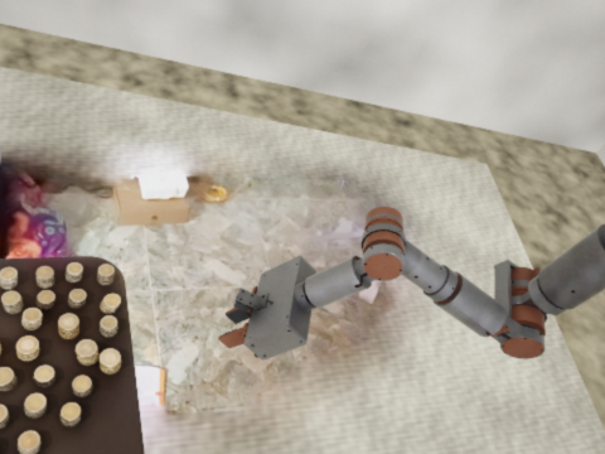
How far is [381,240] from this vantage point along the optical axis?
0.79 m

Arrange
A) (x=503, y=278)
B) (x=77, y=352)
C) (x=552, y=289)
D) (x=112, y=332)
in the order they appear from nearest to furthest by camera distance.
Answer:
1. (x=77, y=352)
2. (x=112, y=332)
3. (x=552, y=289)
4. (x=503, y=278)

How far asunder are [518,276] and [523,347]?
0.12m

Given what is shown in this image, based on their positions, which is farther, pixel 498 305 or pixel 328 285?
pixel 498 305

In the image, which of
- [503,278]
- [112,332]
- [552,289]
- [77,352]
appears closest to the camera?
[77,352]

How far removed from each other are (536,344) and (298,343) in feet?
1.25

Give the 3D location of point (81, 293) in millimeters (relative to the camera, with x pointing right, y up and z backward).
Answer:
(-321, -96, -828)

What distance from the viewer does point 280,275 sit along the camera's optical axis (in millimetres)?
896

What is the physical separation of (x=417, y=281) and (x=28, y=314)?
545 millimetres

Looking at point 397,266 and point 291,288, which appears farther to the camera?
point 291,288

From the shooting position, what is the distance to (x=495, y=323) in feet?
2.85

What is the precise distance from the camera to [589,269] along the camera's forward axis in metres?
0.81

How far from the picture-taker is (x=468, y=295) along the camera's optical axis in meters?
0.85

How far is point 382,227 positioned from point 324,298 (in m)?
0.13

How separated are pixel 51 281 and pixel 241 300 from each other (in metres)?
0.28

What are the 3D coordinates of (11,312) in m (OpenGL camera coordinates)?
(-0.405, -0.118, -0.791)

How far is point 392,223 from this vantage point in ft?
2.67

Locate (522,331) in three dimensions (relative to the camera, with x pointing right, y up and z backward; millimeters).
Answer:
(340, -161, -905)

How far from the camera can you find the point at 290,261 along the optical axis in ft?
2.97

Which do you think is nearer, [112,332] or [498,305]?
[112,332]

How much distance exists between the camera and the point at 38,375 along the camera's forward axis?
732 mm

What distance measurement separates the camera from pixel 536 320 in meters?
0.92

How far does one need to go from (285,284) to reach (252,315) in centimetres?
6.9
